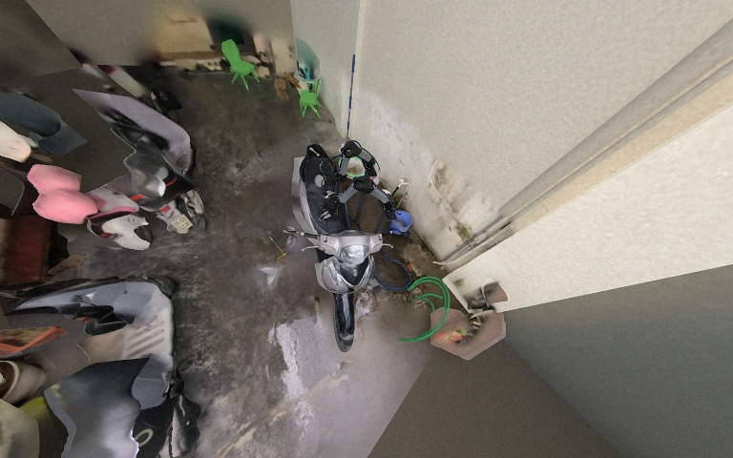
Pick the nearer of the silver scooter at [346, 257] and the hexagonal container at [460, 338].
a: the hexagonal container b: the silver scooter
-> b
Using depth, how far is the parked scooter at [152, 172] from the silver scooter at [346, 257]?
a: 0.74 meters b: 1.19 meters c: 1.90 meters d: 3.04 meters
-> c
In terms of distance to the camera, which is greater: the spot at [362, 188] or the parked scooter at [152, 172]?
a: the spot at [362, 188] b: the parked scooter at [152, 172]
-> b
